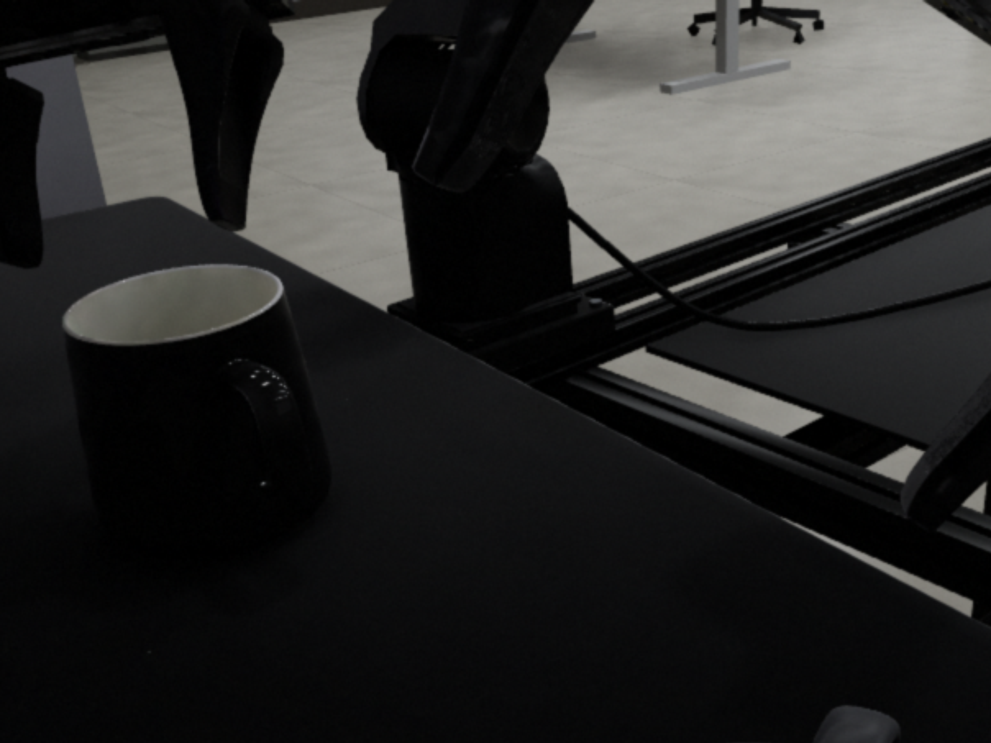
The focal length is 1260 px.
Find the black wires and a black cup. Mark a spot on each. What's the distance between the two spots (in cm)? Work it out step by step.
Black wires: pixel (909, 304), depth: about 83.8 cm
Black cup: pixel (222, 358), depth: about 45.3 cm
Gap in the image plane: about 35.5 cm
Depth gap = 83.8 - 45.3 = 38.5 cm
Total distance = sqrt(gap in the image plane^2 + depth gap^2) = sqrt(35.5^2 + 38.5^2) = 52.4 cm
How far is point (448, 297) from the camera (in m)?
0.730
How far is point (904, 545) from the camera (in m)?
0.623
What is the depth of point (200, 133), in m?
0.429
